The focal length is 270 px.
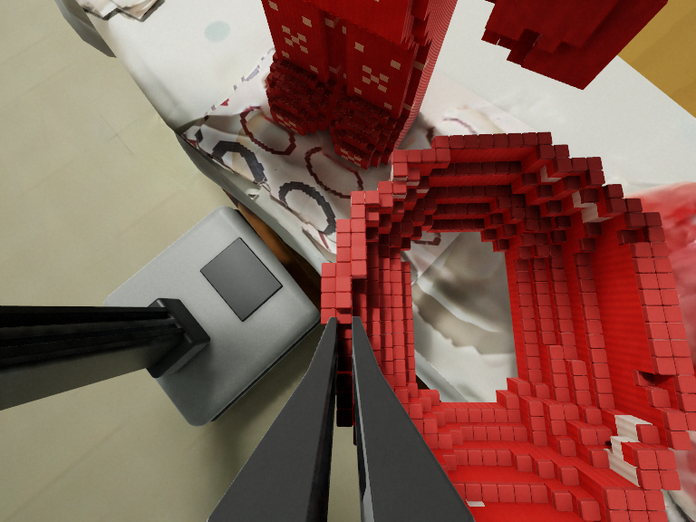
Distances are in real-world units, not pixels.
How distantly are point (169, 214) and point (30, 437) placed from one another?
847mm

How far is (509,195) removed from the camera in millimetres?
155

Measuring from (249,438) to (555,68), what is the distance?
1.084 meters

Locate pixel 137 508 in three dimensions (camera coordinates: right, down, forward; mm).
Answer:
(-660, 777, 836)

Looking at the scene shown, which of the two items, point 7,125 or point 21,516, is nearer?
point 21,516

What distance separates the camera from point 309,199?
24.8cm

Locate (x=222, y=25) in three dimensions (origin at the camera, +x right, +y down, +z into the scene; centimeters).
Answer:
(-13.5, -25.2, 28.6)

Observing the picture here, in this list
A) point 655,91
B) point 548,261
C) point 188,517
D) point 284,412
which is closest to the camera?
point 284,412

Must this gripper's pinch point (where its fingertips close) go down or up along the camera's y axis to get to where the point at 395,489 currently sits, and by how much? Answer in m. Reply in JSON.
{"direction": "down", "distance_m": 0.018}

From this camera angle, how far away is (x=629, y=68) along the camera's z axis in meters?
0.274

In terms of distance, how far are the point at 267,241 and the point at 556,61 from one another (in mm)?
522

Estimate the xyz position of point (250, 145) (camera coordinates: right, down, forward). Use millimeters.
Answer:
(-94, -112, 259)

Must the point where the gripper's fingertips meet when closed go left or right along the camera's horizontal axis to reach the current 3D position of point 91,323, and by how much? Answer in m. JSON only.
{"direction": "left", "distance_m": 0.430}

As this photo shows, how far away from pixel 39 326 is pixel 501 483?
0.562 metres

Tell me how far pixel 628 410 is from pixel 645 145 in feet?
0.908

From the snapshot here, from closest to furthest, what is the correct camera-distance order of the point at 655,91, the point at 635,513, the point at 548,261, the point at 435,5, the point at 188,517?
the point at 635,513 < the point at 435,5 < the point at 548,261 < the point at 655,91 < the point at 188,517

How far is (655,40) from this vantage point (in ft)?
2.123

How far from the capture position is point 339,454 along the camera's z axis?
861 mm

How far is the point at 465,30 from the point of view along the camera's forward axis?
28.4 centimetres

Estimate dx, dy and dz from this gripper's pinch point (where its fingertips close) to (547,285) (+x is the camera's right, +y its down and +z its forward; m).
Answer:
(0.116, -0.015, 0.031)

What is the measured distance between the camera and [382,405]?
74 millimetres

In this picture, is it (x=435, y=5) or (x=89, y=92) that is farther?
(x=89, y=92)

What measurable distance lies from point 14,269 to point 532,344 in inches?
61.24

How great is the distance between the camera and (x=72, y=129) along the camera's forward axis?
1.072 meters

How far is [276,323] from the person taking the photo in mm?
748

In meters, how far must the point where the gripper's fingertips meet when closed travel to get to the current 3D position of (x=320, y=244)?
0.128

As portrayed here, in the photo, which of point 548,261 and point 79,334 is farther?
point 79,334
